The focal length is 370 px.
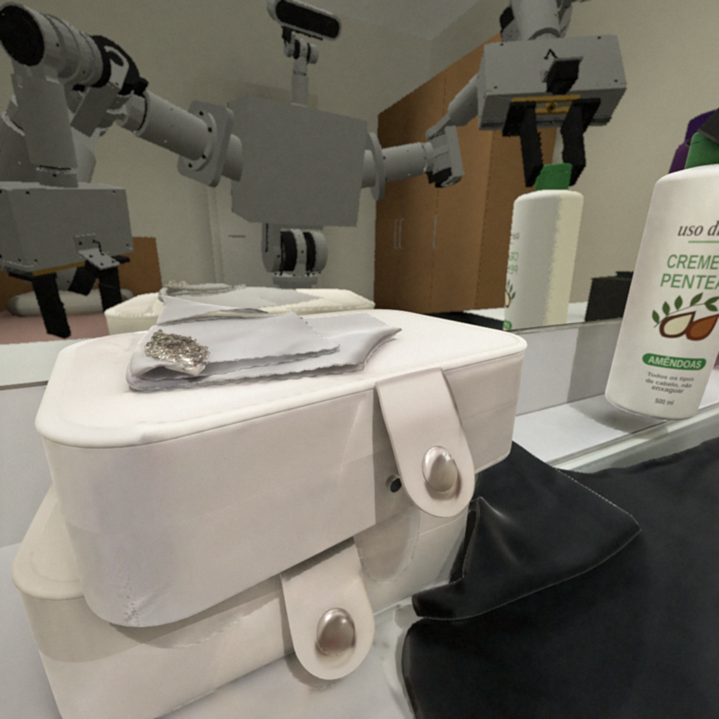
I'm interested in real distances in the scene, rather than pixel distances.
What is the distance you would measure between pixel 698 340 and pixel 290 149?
1.062 ft

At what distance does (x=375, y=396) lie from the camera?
0.116 metres

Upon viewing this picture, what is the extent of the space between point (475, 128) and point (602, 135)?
0.139 meters

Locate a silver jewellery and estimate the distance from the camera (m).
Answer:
(185, 354), 0.106 m

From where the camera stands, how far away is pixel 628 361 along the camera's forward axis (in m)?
0.314

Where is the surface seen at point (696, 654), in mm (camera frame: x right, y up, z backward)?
(135, -118, -146)

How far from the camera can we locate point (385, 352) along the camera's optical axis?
0.146m

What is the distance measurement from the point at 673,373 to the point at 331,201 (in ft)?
0.972

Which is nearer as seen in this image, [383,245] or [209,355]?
[209,355]

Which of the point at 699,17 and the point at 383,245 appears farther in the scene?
the point at 699,17

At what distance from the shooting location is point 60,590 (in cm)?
10.4

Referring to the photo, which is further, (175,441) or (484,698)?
(484,698)

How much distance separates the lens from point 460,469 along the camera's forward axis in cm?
11.7

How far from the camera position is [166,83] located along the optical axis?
0.179 m

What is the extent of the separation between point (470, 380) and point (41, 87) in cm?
22.3

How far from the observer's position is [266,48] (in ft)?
0.630

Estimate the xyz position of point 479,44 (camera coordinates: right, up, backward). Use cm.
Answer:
(7.9, 20.8, -24.2)

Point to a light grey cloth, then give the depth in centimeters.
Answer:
(227, 335), 13.5 centimeters

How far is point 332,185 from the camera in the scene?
0.225 m
